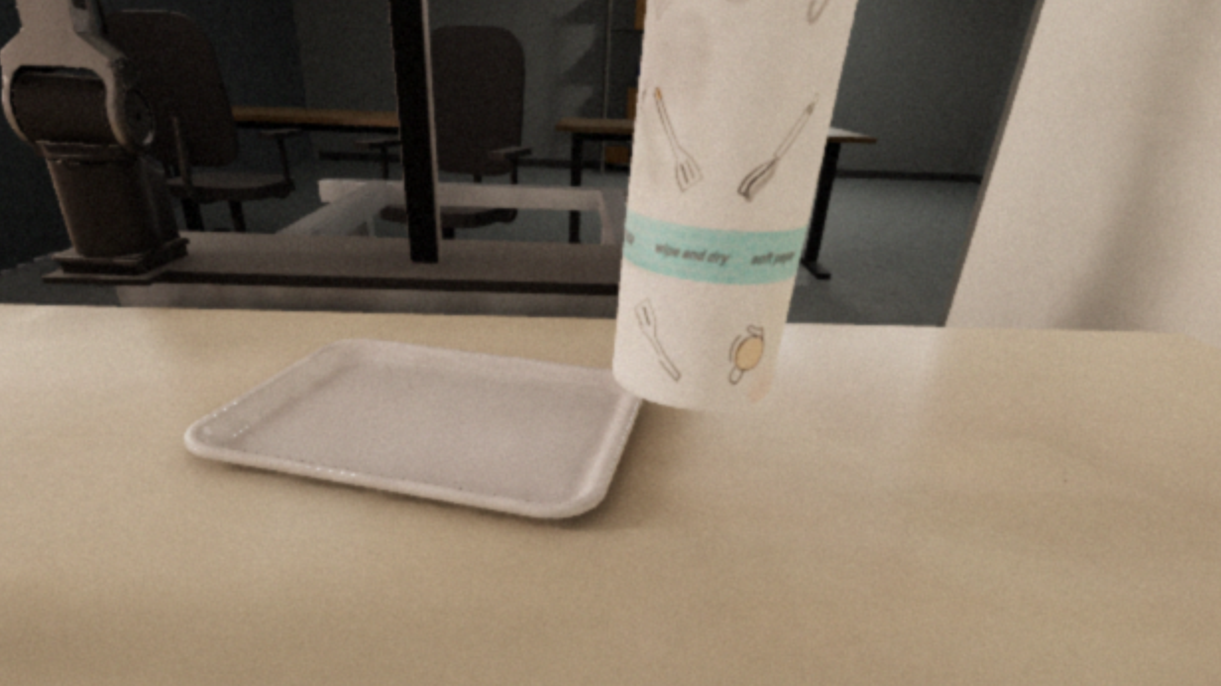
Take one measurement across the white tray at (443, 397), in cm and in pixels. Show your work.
Actual span ~ 26.3 cm
Opposite edges: (235, 398), (624, 450)
Span in pixels = sqrt((624 - 235)**2 + (450 - 398)**2) = 392 px
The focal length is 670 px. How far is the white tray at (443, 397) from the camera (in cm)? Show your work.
Distance = focal length * actual span / span in pixels = 670 * 26.3 / 392 = 45.0 cm
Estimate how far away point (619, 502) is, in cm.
37.5
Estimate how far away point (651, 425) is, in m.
0.460
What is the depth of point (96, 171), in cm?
58.5
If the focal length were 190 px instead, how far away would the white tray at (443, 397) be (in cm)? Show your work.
Distance = focal length * actual span / span in pixels = 190 * 26.3 / 392 = 12.7 cm
